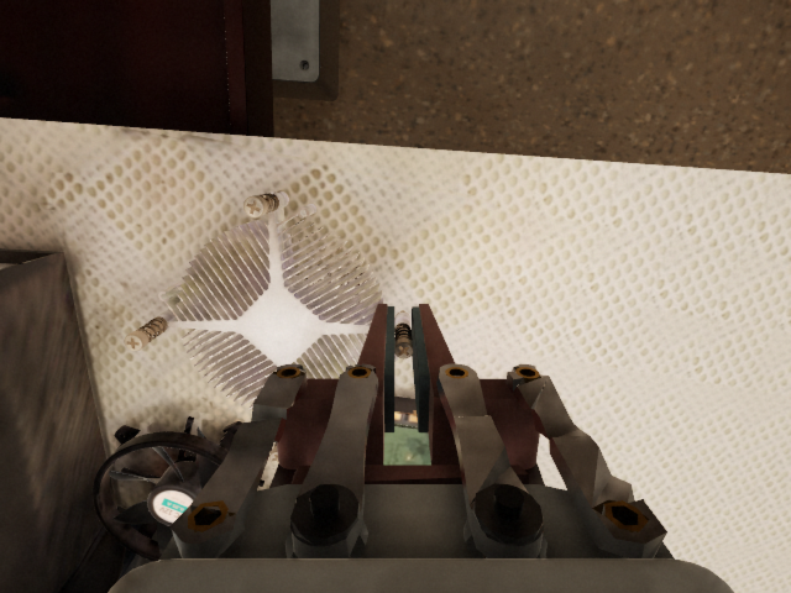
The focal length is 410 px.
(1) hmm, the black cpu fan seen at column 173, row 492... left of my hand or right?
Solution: left
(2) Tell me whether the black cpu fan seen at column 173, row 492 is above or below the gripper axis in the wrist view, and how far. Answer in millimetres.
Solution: down 119 mm
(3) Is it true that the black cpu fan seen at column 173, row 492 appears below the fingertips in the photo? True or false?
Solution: true
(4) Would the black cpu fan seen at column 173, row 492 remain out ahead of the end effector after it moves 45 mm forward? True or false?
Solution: false
